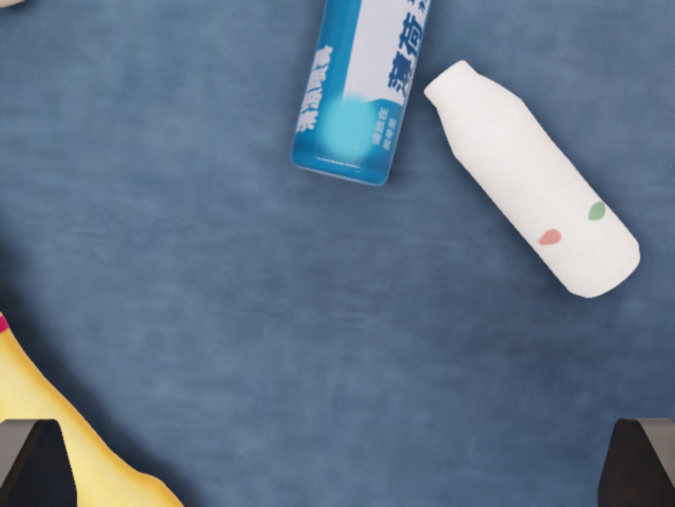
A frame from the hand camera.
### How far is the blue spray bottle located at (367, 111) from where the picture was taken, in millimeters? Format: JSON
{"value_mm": 288}

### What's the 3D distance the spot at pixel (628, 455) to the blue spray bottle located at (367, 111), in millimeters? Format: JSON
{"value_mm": 207}

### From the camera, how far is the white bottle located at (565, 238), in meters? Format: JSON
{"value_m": 0.300}

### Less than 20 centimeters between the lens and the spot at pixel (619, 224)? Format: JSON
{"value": false}

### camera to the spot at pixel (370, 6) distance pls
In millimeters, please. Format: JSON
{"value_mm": 284}

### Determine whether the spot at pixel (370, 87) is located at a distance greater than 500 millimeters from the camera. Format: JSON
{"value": false}

